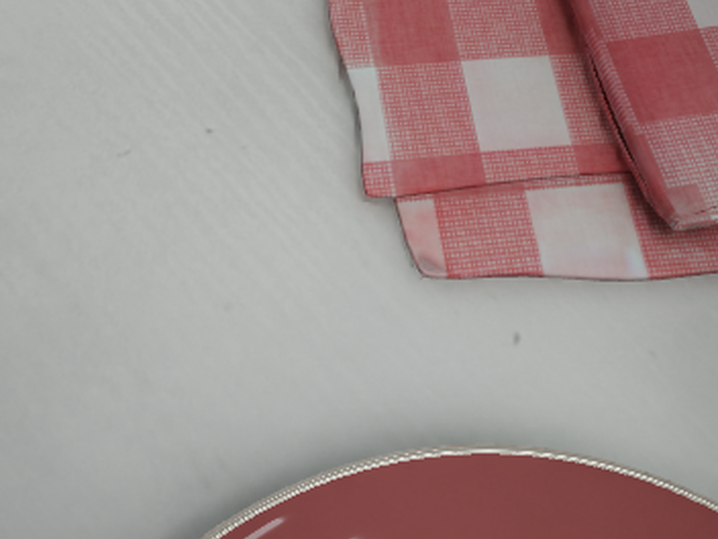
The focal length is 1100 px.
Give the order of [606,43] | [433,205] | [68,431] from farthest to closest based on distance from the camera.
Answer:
[606,43] > [433,205] > [68,431]

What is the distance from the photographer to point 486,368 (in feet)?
0.942

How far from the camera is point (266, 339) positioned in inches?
11.26

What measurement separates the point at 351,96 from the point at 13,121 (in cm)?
9.7

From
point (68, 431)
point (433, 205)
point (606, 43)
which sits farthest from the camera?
point (606, 43)

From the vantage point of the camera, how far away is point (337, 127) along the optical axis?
0.315 m

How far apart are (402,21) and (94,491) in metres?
0.161

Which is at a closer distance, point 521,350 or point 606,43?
point 521,350

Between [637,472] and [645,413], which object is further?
[645,413]

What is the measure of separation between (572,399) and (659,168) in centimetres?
7.2

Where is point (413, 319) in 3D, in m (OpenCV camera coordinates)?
(0.014, 0.013, 0.292)

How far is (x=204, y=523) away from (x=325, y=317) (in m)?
0.062

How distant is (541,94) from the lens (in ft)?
1.048

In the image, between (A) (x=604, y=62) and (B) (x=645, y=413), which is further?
(A) (x=604, y=62)

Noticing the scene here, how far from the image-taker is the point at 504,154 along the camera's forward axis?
1.017 feet

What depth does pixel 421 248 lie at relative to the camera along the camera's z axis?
0.974 ft

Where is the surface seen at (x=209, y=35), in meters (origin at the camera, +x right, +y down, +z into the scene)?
(-0.045, -0.070, 0.326)

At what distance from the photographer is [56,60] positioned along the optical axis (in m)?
0.318

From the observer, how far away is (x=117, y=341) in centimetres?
28.3

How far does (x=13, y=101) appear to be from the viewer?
12.25 inches

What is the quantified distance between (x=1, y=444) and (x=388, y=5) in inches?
6.59

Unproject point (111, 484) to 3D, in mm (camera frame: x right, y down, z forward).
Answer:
(-60, 53, 267)

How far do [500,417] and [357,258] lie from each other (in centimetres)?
5.7
